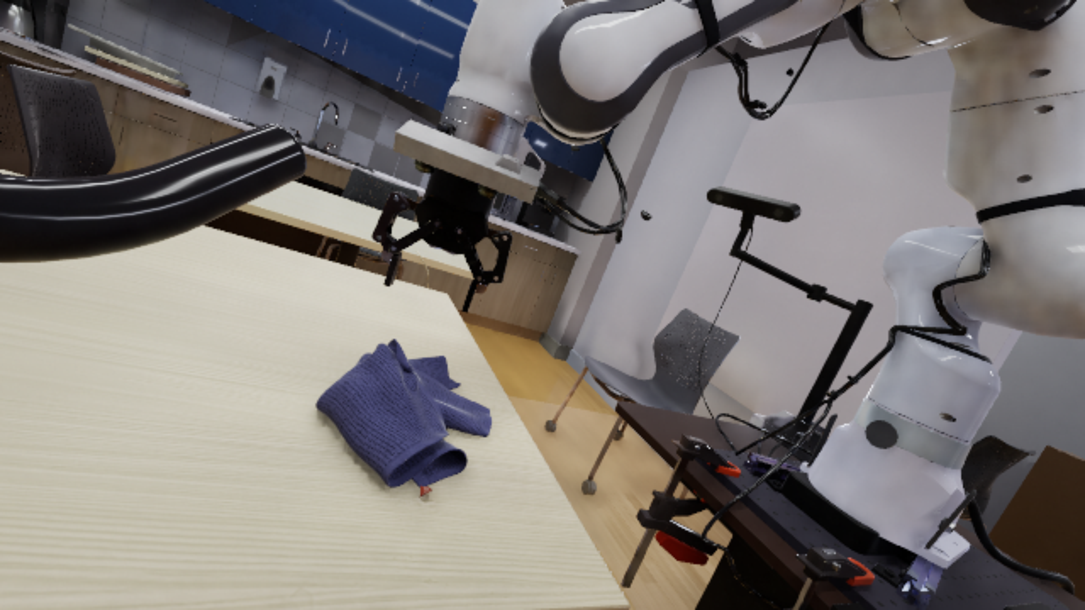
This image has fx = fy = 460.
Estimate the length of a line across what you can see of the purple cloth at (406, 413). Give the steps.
Actual size: about 16.8 cm
Edge pixels: (360, 357), (457, 474)
Size in the image = sqrt((457 - 360)^2 + (474 - 357)^2) = 152 px
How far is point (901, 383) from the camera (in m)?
0.559
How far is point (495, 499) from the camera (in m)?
0.464
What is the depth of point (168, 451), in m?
0.364
